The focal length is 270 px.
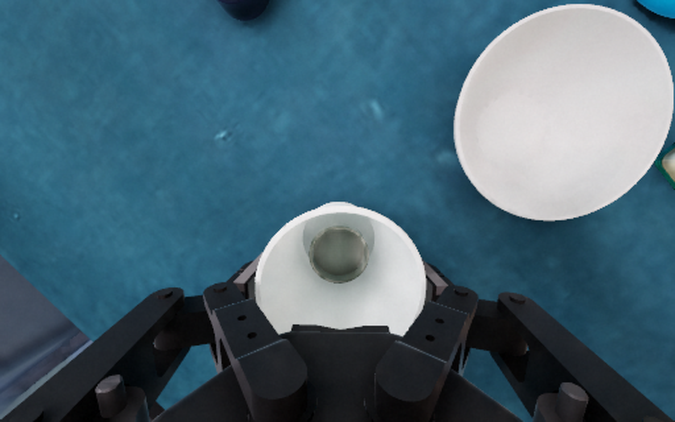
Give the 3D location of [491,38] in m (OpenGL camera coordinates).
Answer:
(0.110, 0.123, -0.194)

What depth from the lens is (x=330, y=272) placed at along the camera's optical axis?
7.51 inches

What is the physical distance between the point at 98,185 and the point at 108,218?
29 mm

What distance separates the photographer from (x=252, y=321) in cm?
7.8

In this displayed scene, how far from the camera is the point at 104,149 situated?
0.22m

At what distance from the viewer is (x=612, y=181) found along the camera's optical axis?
0.16 meters

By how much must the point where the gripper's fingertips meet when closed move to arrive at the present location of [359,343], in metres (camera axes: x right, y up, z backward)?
(0.005, -0.007, 0.075)

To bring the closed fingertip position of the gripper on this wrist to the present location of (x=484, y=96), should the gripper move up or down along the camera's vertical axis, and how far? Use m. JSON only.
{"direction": "up", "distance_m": 0.111}

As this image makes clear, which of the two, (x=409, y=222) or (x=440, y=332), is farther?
(x=409, y=222)

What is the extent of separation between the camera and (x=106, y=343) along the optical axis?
76mm

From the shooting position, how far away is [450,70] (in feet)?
0.65

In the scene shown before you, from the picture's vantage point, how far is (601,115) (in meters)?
0.17

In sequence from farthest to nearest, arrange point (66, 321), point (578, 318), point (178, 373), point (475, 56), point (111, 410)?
point (66, 321) > point (178, 373) > point (578, 318) > point (475, 56) > point (111, 410)

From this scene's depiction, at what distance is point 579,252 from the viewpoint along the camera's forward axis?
0.22m

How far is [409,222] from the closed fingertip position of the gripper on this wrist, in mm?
90

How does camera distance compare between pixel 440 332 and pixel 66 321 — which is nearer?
pixel 440 332

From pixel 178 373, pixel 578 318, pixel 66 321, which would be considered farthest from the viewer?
pixel 66 321

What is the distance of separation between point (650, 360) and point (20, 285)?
68.6 cm

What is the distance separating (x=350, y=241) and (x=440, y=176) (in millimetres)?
91

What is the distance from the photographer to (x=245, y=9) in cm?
18.6

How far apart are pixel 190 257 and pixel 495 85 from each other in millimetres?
273

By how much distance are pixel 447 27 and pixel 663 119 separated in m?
0.14

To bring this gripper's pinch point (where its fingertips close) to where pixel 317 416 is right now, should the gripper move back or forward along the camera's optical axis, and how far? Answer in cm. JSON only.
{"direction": "back", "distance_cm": 9.6}

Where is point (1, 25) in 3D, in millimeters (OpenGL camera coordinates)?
(-262, 145, -212)

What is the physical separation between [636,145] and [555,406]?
177mm

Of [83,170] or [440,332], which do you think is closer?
[440,332]

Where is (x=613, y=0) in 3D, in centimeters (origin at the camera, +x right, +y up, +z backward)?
(19.0, 14.4, -18.6)
